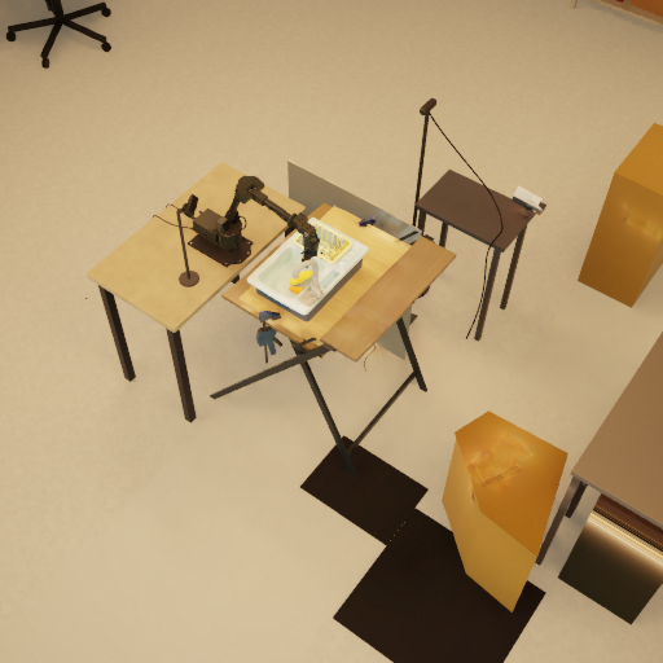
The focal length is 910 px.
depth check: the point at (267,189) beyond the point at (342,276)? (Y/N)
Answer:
Y
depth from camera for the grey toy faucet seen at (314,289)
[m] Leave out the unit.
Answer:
3.11
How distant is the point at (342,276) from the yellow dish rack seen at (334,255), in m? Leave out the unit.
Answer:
0.11
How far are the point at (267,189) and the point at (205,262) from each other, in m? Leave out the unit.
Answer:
0.46
